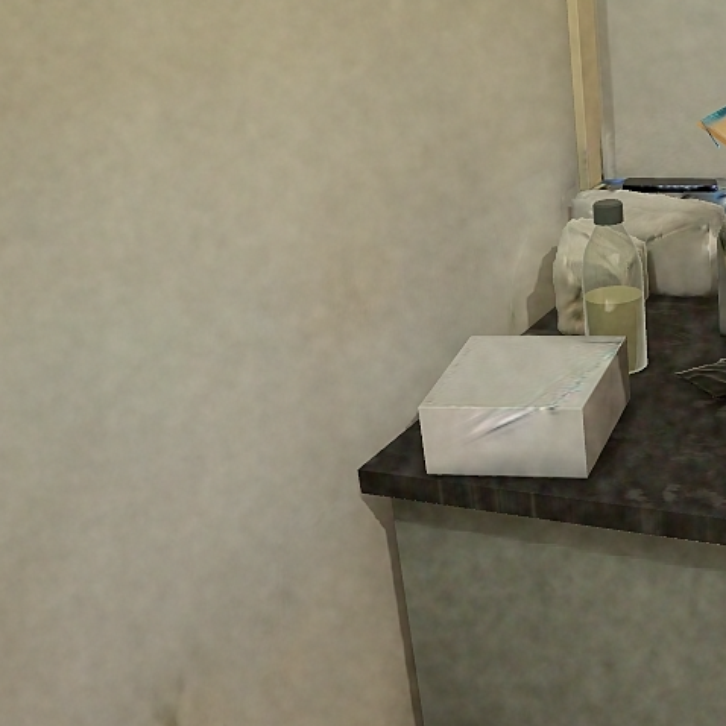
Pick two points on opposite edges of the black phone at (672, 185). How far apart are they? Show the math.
Actual span ≈ 11.8 cm
Endpoints: (623, 185), (718, 185)
Apparent span = 718 - 623 = 95 px
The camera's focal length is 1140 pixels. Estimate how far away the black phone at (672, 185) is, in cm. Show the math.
Distance from the camera = focal length · actual span / apparent span = 1140 · 11.8 / 95 = 141.6 cm
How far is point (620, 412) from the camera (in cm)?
105.5
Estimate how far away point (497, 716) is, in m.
1.08
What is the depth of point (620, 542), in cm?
94.3
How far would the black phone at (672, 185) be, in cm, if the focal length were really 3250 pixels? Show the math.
Distance from the camera = focal length · actual span / apparent span = 3250 · 11.8 / 95 = 403.7 cm
